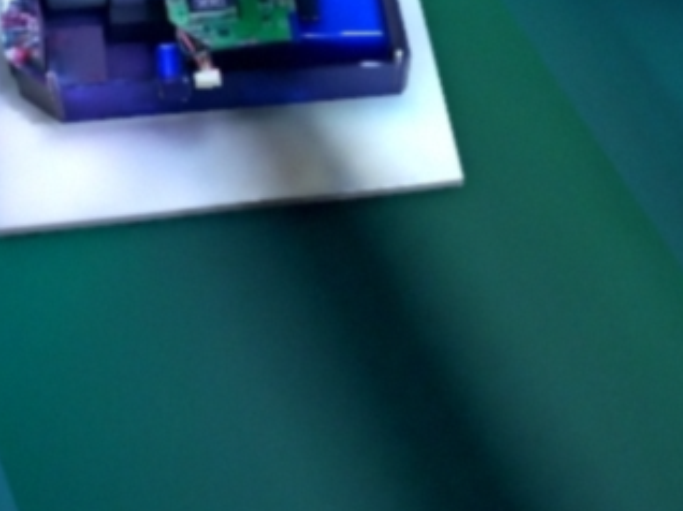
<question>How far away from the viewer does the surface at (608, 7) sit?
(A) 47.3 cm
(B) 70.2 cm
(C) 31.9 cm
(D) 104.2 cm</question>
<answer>(B) 70.2 cm</answer>
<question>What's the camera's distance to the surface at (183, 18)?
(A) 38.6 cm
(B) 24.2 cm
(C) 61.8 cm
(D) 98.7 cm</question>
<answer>(C) 61.8 cm</answer>
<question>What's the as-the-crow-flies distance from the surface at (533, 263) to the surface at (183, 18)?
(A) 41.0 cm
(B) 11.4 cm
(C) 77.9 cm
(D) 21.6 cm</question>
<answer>(D) 21.6 cm</answer>
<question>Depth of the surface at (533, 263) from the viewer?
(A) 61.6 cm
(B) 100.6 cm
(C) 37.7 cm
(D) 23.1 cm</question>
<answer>(A) 61.6 cm</answer>
